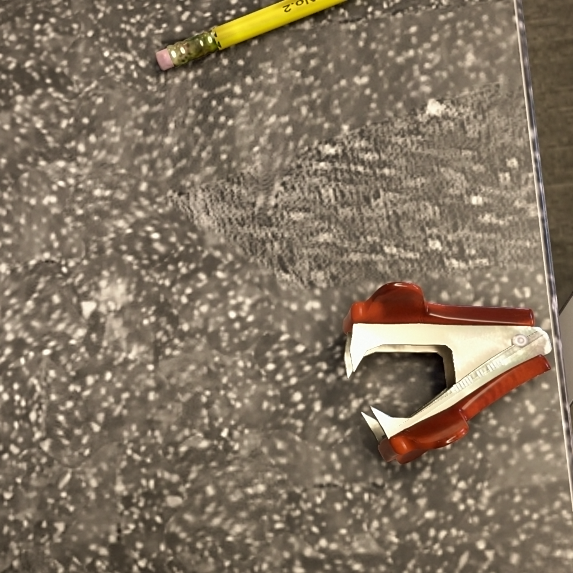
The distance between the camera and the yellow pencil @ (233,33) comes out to 32.7 centimetres.
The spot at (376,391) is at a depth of 30.3 centimetres.
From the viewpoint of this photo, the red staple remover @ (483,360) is 28.3 centimetres away.
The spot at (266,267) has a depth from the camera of 31.6 centimetres.
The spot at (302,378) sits 30.7 centimetres from the camera.
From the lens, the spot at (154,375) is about 31.5 centimetres away.
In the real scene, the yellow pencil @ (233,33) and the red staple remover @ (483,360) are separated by 13.1 centimetres, point to point.
